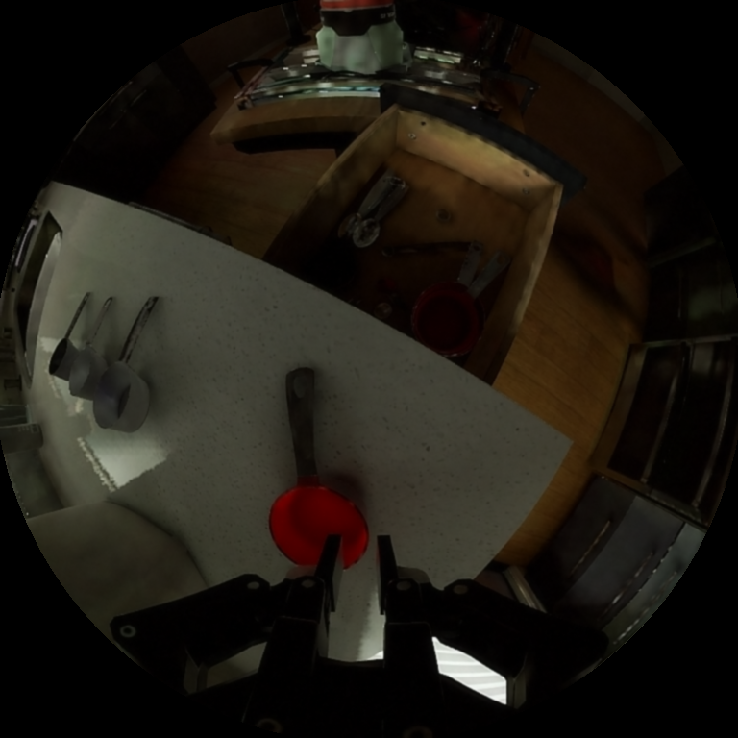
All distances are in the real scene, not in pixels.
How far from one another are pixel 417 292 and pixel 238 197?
1434 millimetres

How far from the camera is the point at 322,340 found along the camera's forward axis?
16.9 cm

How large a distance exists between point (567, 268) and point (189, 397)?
1.560 metres

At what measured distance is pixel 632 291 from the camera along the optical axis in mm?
975

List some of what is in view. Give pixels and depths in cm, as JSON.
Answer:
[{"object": "metal measuring cup", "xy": [117, 396], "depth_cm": 16.7}]

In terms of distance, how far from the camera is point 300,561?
0.133 metres

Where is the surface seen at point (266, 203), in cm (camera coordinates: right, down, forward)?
(-54.4, -88.1, 110.6)

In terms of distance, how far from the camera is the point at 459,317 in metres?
0.303

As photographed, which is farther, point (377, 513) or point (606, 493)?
point (606, 493)

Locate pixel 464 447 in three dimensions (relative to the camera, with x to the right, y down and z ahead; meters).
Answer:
(0.065, 0.054, 0.164)

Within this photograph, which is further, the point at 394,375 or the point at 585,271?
the point at 585,271

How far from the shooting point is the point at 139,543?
0.456 ft

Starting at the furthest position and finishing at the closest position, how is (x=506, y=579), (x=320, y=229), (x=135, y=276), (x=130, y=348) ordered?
(x=506, y=579) > (x=320, y=229) > (x=135, y=276) > (x=130, y=348)

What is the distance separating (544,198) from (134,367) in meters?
0.550

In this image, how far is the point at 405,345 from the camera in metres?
0.166

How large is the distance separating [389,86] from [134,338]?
0.439m

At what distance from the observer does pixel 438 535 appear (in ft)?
0.541

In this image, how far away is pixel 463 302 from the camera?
286mm
